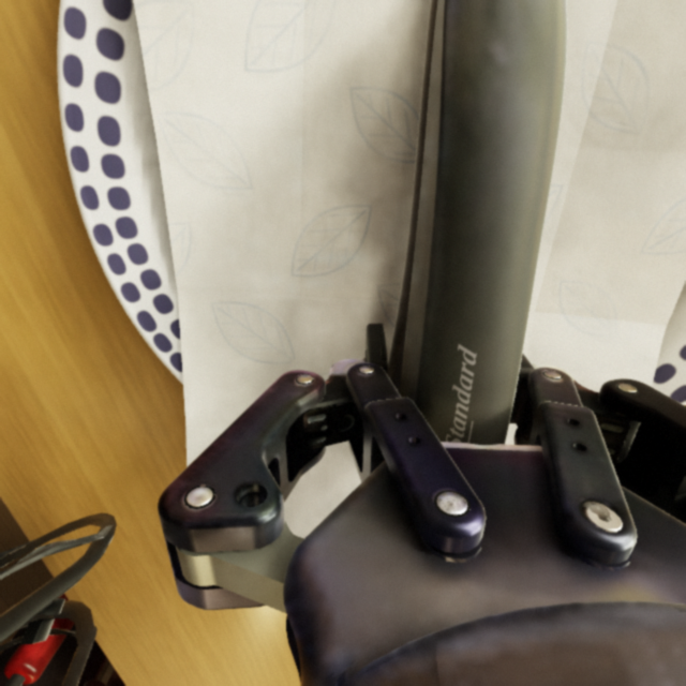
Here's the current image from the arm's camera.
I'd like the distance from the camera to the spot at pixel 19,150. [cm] roughly 15.8 cm
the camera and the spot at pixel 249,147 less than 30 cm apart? yes
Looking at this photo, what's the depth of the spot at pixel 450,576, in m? roughly 0.069 m
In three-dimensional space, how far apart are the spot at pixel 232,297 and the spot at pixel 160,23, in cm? roughly 8.9 cm
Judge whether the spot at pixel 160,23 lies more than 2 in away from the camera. yes
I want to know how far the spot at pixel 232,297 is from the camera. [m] roughly 0.167 m
